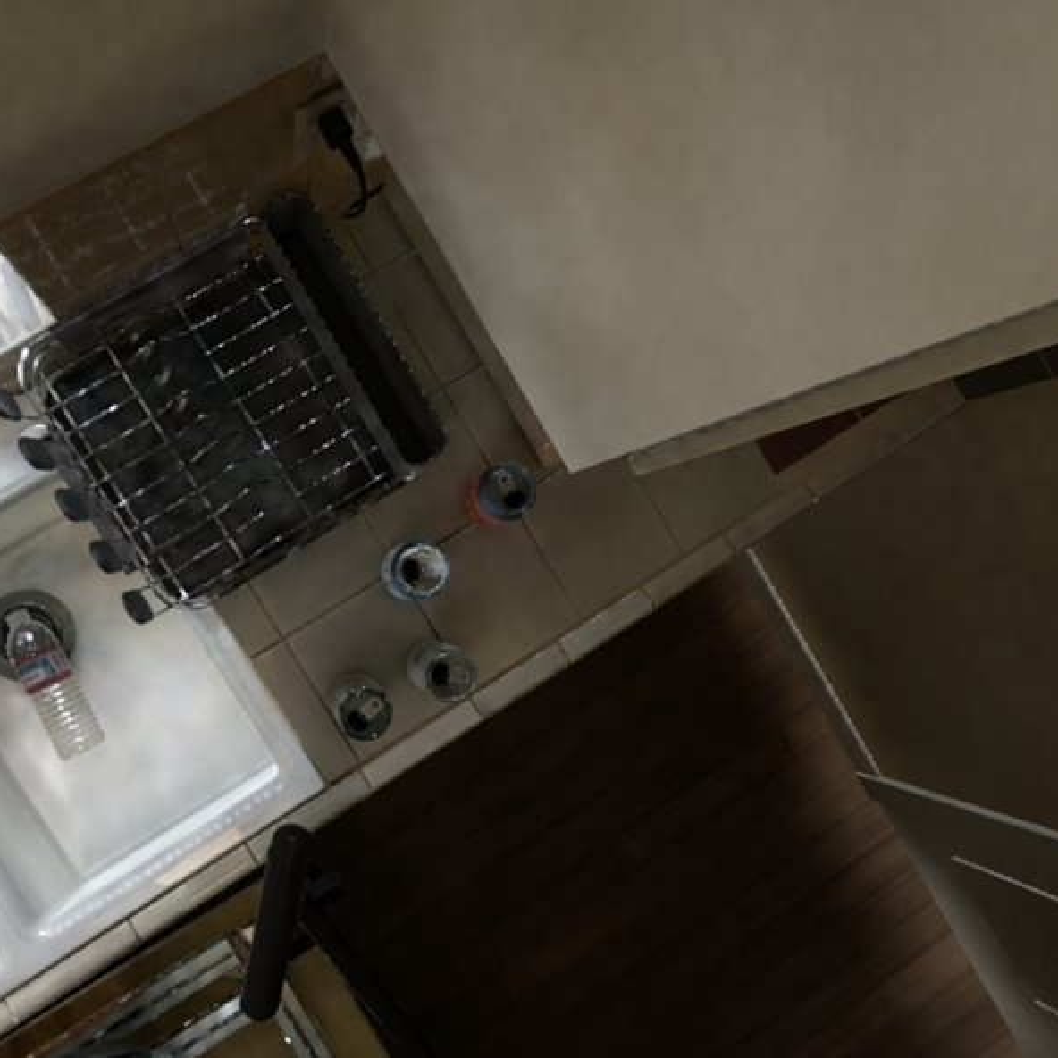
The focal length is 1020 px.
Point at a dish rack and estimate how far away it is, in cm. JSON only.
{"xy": [195, 268], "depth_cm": 108.8}
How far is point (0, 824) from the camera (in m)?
1.19
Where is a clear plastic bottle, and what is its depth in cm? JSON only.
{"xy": [40, 649], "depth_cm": 127.3}
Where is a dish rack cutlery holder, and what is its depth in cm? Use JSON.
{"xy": [304, 270], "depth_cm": 113.1}
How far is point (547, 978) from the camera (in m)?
2.16
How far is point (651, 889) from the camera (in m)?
2.20
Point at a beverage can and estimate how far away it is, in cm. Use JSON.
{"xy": [354, 705], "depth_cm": 103.4}
